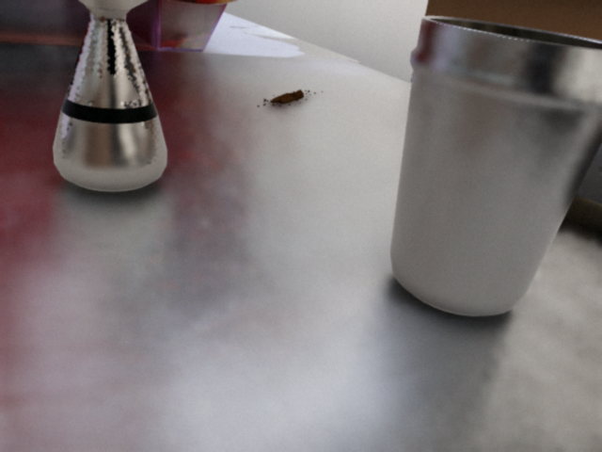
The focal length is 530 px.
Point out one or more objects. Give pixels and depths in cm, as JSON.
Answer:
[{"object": "silver coffee tamper", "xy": [98, 134], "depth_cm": 19.0}, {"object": "metal cup", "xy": [470, 170], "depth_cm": 13.4}]

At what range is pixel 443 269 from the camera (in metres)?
0.149

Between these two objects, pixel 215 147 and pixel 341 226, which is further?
pixel 215 147

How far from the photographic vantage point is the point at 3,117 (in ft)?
0.880

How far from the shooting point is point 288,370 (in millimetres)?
128

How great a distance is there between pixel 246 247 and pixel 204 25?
403 mm

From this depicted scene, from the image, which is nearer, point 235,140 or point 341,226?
point 341,226

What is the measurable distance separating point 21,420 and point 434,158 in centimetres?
11.2

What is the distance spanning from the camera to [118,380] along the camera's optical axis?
0.118m

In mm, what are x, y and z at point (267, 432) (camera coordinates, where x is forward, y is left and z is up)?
(110, 7, -43)

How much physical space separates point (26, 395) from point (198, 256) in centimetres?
6.9

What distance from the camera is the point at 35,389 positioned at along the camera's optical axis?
113 mm

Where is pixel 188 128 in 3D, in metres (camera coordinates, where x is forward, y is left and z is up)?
(0.291, 0.062, 0.053)

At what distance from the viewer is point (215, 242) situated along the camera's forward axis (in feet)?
0.591

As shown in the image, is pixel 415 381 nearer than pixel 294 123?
Yes

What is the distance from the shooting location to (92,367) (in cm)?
12.0

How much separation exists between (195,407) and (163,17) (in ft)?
1.519

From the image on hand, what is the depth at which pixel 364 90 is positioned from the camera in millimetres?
450
